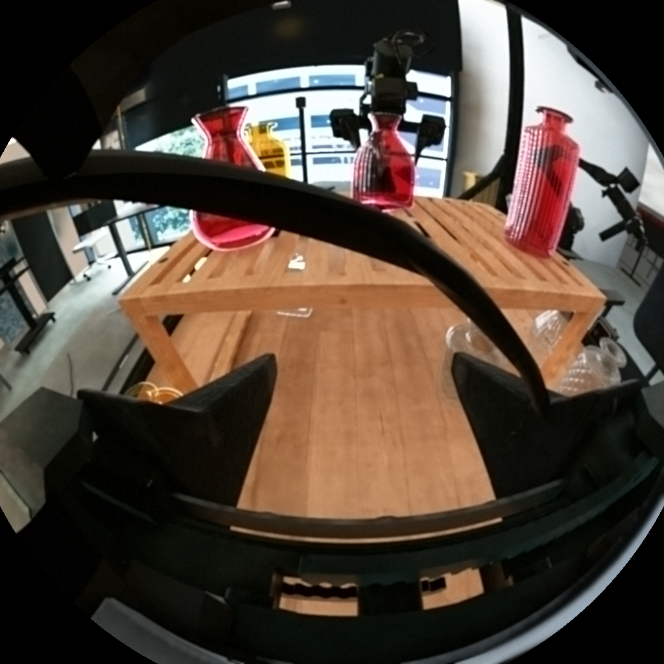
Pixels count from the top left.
**From the camera's viewpoint, is the spot at pixel (410, 511) closer in than the wooden slatted shelf at (205, 293)?
(1) No
(2) Yes**
1

**From the camera's viewpoint, is the red vase at (556, 169) closer in than the spot at pixel (402, 480)?
(1) No
(2) Yes**
2

**From the camera's viewpoint, is the spot at pixel (537, 306) closer in than the spot at pixel (222, 469)?
(1) No
(2) Yes**
1

**From the camera's viewpoint, is the spot at pixel (385, 263) closer in than the spot at pixel (362, 98)?
(1) No
(2) Yes**
2

**how far apart the red vase at (556, 169) and the wooden slatted shelf at (205, 293)
(1) 26.8 centimeters
(2) 89.4 centimeters
(3) 48.9 centimeters**
1

